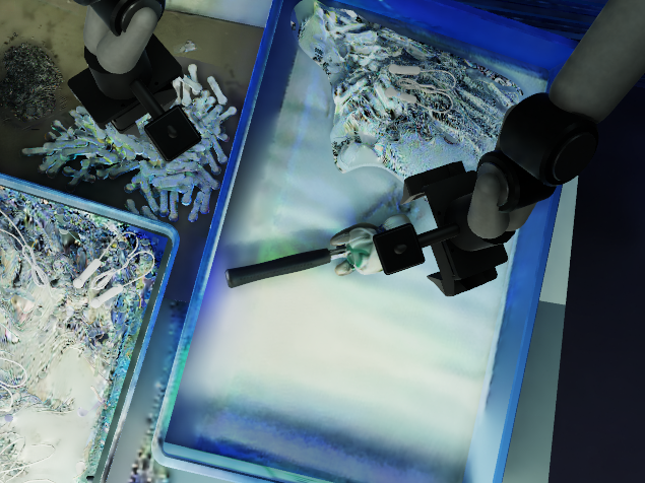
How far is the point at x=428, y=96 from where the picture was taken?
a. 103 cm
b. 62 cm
a
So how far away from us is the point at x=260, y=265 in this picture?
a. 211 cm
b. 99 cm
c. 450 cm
b
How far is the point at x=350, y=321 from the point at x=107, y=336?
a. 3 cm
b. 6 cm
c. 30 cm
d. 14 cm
c
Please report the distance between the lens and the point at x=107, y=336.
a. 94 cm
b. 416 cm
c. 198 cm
a
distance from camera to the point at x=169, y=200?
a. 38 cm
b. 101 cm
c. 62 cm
b
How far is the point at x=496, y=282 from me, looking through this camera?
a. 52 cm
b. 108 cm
b
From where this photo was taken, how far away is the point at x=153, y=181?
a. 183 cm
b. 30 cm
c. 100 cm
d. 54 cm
c
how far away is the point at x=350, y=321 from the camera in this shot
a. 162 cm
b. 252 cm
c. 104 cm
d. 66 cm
c
